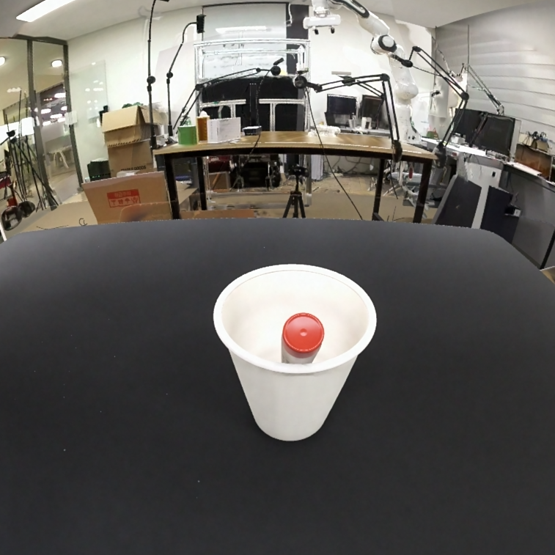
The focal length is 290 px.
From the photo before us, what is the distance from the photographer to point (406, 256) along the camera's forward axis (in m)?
0.428

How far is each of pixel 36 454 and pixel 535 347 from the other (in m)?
0.536

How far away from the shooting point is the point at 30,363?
228mm

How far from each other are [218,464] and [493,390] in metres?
0.256

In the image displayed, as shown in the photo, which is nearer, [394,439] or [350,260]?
[394,439]

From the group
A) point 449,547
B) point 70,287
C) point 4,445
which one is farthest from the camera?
point 70,287

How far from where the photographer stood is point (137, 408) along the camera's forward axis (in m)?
0.205

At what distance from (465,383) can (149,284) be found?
0.396 metres

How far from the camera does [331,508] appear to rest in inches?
5.63

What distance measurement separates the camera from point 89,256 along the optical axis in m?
0.434

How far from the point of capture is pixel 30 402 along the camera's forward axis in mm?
188

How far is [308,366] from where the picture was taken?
0.118 metres

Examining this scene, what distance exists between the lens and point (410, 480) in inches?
6.02

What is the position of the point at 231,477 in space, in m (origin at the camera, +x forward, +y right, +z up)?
(0.163, -0.032, -0.140)

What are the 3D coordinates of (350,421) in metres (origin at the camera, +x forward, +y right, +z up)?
(0.202, 0.058, -0.114)

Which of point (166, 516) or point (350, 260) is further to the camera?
point (350, 260)

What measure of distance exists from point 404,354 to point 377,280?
0.133m
